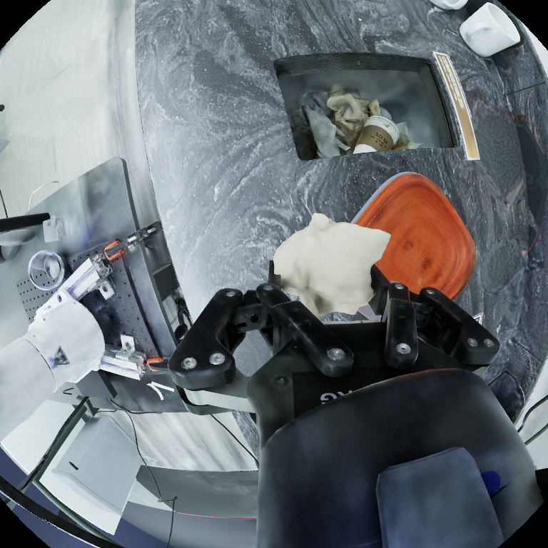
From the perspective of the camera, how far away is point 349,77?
0.373 metres

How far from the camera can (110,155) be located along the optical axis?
3.300 ft

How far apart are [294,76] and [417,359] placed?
0.498m

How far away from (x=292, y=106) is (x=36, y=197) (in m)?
1.759

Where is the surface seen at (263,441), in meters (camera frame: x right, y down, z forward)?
(-0.003, 0.044, 0.054)

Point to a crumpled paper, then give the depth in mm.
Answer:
(328, 255), 141 mm

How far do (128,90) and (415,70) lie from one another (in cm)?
140.0

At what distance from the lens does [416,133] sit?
1.623 feet

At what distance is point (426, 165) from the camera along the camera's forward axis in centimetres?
25.3

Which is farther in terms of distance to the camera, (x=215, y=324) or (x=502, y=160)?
(x=502, y=160)

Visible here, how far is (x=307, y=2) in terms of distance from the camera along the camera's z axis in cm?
18.5

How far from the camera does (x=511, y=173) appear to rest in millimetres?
245

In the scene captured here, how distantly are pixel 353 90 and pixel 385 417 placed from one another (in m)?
0.612

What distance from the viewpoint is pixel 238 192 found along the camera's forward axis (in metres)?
0.267

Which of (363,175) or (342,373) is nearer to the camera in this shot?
(342,373)

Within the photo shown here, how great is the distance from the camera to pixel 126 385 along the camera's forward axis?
501 millimetres

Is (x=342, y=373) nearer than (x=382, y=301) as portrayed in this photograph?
Yes

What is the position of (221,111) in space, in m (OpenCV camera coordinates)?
(-0.062, -0.192, 0.239)
